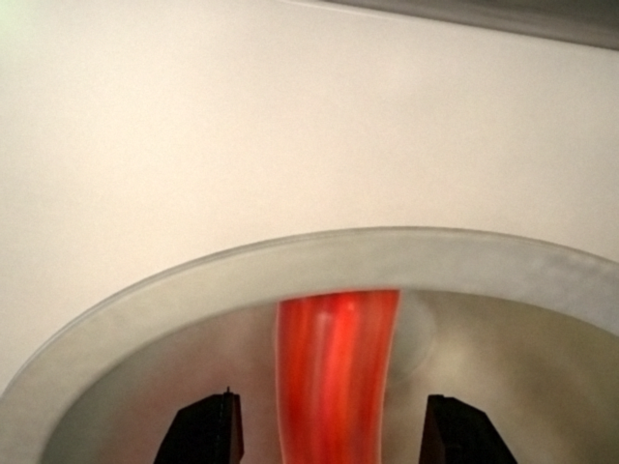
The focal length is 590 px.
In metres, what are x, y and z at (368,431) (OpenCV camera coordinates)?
(0.013, 0.046, 0.134)

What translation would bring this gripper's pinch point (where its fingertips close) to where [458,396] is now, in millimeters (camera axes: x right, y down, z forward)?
(41, 6, 44)

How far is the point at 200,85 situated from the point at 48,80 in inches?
0.72

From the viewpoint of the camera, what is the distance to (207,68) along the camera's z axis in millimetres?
70

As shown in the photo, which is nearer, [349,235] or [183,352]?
[349,235]

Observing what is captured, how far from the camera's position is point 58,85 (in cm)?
7.1

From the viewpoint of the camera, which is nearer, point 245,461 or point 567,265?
point 567,265

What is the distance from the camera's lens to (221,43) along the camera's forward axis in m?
0.068

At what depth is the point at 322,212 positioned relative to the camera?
3.20 inches

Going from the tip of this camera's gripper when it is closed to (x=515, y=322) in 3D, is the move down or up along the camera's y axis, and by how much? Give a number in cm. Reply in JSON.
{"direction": "up", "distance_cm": 2.1}

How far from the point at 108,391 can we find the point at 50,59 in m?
0.092

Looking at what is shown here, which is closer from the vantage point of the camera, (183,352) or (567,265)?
(567,265)

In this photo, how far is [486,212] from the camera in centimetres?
8.1

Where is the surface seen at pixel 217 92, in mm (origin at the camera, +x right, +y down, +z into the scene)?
(-11, -17, 71)

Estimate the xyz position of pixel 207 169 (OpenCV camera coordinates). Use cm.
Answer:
(-1.3, -0.8, 7.7)

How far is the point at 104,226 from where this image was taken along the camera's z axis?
8.3 centimetres

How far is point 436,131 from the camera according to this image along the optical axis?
2.93 inches

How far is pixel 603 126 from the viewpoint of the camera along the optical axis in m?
0.074

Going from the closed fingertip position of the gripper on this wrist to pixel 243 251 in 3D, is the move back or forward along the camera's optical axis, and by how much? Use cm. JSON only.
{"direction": "back", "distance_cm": 5.3}

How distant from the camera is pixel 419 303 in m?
0.167

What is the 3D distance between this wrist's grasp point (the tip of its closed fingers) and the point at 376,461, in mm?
19

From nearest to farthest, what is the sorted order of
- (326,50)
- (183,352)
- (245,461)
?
1. (326,50)
2. (183,352)
3. (245,461)

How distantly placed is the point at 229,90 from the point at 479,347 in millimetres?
126

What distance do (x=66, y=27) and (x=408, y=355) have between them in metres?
0.140

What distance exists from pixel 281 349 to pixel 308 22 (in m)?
0.077

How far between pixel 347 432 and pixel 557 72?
0.089 metres

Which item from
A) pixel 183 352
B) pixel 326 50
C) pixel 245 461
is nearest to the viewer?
pixel 326 50
